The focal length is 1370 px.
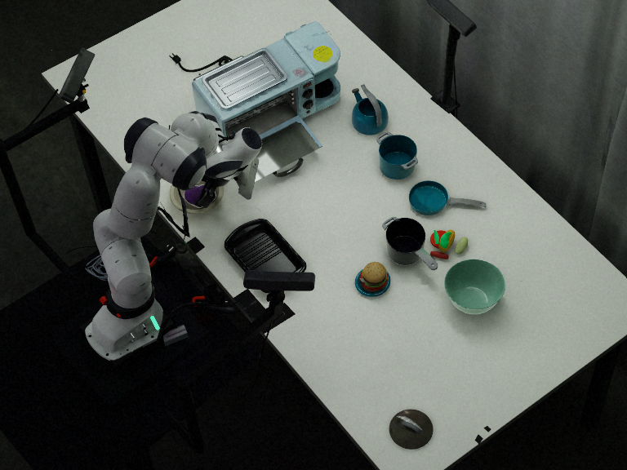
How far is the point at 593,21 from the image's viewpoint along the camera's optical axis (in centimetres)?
365.1

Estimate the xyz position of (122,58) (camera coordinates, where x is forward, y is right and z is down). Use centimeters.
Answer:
(439.5, -61.2, -56.7)

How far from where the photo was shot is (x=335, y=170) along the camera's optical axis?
161.90 inches

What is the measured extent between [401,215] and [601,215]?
62.4cm

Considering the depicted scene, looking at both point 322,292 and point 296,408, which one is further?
point 296,408

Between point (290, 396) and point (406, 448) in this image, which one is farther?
point (290, 396)

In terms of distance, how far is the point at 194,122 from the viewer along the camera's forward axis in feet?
11.194

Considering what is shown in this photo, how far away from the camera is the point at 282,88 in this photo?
404.1cm

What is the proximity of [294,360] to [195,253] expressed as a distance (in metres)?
0.460

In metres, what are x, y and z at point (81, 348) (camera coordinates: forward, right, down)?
(3.839, -0.651, 0.317)

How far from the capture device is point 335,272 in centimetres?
390.8

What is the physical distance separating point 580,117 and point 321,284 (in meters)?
0.894

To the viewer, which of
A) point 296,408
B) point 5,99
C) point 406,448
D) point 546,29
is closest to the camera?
point 406,448

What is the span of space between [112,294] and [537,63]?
4.617ft

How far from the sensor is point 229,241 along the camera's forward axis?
155.86 inches

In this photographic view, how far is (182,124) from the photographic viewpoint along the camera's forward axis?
11.191ft

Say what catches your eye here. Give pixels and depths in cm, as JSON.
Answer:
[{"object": "mint green bowl", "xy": [479, 290], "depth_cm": 384.9}, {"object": "light blue toaster oven", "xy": [310, 93], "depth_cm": 409.7}, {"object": "toy hamburger", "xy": [375, 278], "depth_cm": 381.9}, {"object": "grey tray", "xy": [249, 82], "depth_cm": 405.9}, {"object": "teal pot", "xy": [405, 160], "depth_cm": 412.0}, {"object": "round pot lid", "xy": [407, 427], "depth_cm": 361.4}]

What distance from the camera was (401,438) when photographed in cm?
360.1
